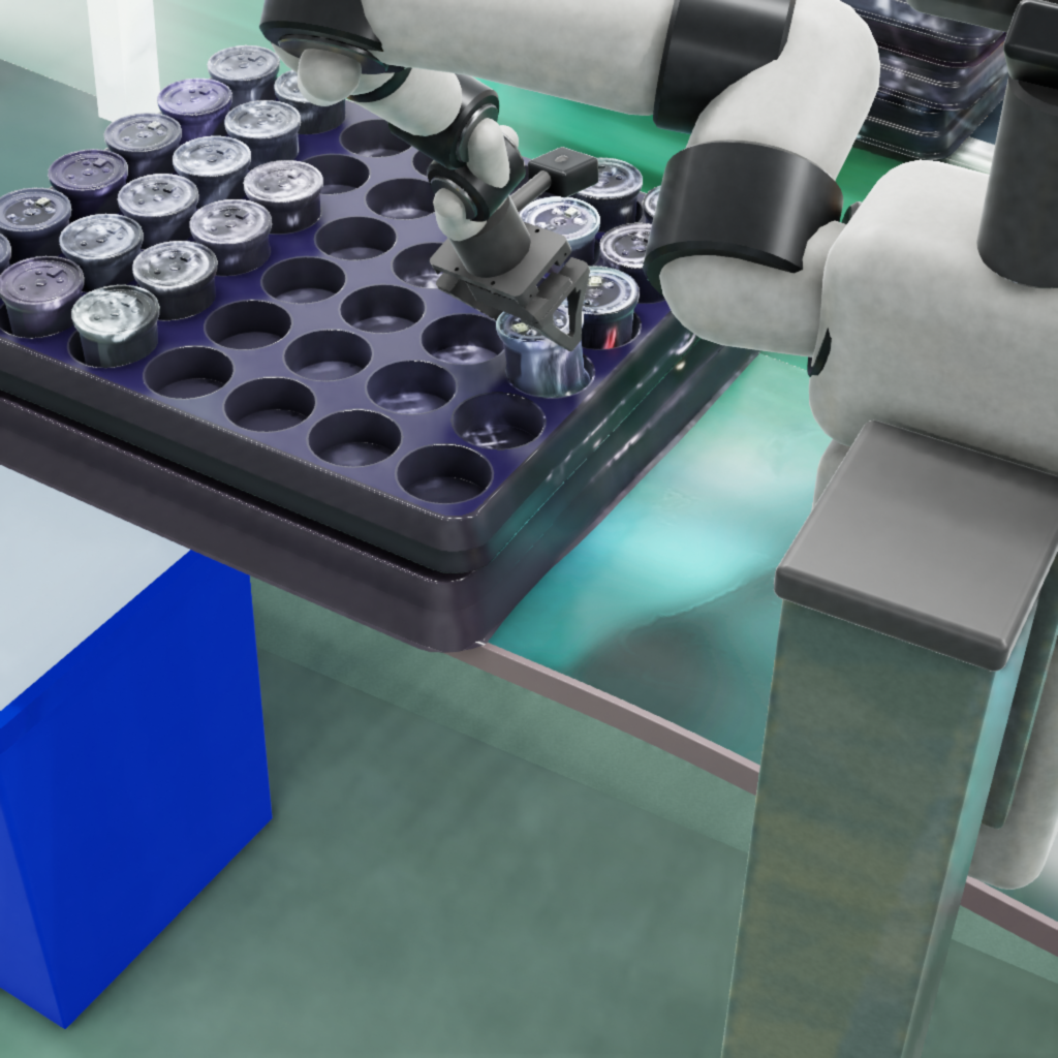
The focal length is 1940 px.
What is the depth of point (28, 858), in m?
1.93
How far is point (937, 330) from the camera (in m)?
0.94
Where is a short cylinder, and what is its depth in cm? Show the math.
Pixel: (287, 193)
Edge pixels: (247, 196), (320, 196)
Span in the image = 320 - 247 = 73 px
Physical span ≈ 6.5 cm
Depth = focal length × physical span / span in the image = 1940 × 6.5 / 73 = 172.7 cm
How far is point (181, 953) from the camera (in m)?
2.20
